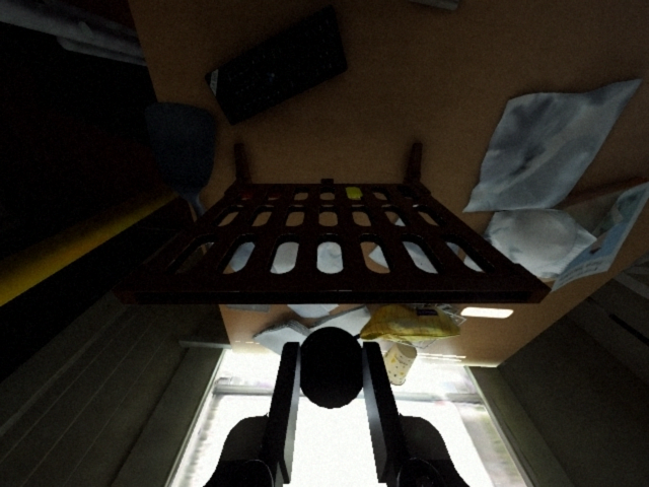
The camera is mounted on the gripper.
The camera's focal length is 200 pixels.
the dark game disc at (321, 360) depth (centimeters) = 9.4
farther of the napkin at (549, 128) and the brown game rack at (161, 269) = napkin
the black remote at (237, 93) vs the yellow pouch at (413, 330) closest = black remote
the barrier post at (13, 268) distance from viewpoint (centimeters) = 36.3
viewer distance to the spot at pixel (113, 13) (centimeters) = 72.1
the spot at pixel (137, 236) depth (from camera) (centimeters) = 118.6
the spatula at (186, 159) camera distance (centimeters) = 28.5
